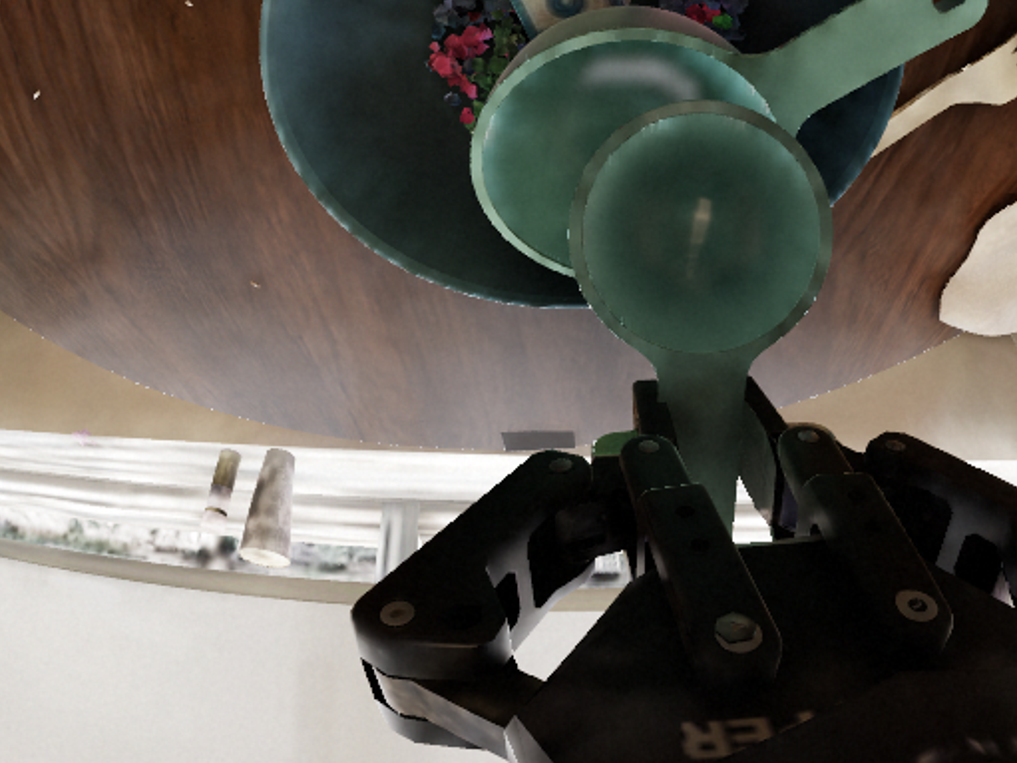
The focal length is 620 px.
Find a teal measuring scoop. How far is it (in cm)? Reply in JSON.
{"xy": [673, 222], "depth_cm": 16.2}
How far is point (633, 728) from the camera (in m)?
0.066
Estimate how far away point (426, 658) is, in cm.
7.9
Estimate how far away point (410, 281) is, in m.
0.289
